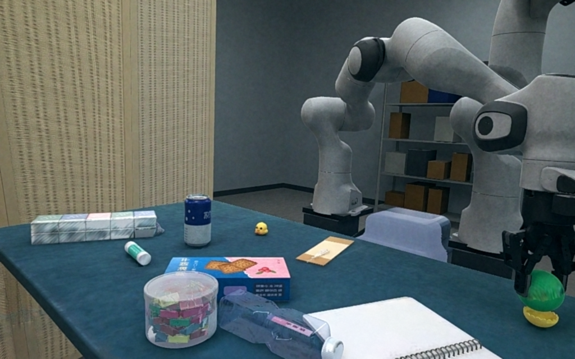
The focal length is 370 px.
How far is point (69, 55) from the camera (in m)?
1.376
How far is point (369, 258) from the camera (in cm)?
87.1
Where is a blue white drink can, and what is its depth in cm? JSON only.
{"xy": [199, 237], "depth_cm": 89.0}
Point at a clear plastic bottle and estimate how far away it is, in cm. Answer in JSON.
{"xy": [258, 312], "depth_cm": 50.5}
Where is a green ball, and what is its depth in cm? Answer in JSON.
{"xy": [548, 289], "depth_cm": 57.0}
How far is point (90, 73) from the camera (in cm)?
145.6
